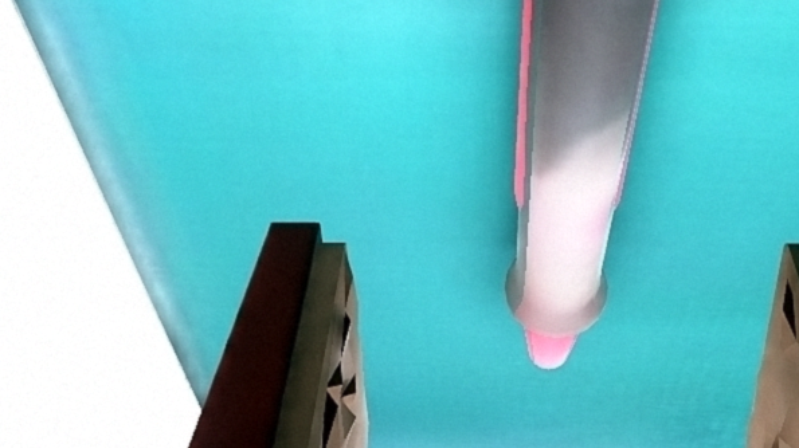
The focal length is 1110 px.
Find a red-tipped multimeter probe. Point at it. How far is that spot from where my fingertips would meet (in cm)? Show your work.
Where the fingertips would meet: pixel (560, 348), depth ~ 8.5 cm
Red-tipped multimeter probe: pixel (570, 79), depth ~ 10.6 cm
Ahead = object depth - fingertip depth = 10.6 - 8.5 = 2.1 cm
Right of the fingertips ~ 0.2 cm
Down from the fingertips ~ -2.2 cm
Distance = sqrt(ahead**2 + right**2 + down**2) = sqrt(2.1**2 + 0.2**2 + (-2.2)**2) = 3.0 cm
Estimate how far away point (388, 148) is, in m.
0.138
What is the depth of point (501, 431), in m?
0.217
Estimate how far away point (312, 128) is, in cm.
13.4
